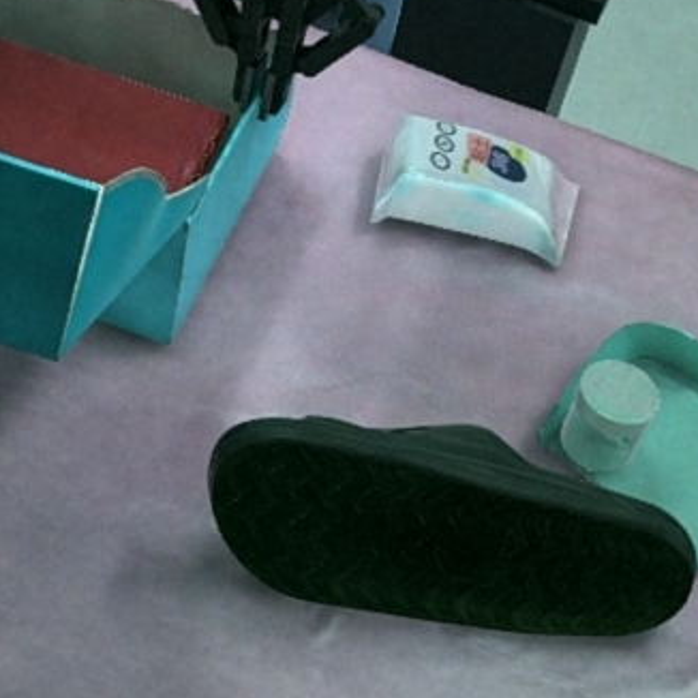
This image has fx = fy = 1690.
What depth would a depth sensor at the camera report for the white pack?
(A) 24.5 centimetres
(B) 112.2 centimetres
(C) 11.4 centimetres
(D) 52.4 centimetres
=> (B) 112.2 centimetres
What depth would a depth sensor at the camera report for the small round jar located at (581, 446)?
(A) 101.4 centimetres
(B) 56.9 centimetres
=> (A) 101.4 centimetres
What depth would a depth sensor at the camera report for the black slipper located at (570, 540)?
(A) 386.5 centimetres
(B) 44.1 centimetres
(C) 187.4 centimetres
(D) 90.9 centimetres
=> (D) 90.9 centimetres
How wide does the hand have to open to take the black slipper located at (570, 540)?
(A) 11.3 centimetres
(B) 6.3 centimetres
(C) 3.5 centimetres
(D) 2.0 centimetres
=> (A) 11.3 centimetres
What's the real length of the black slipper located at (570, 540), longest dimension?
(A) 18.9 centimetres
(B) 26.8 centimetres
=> (B) 26.8 centimetres
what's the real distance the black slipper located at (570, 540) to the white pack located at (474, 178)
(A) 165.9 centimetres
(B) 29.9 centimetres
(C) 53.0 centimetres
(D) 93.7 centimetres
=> (B) 29.9 centimetres
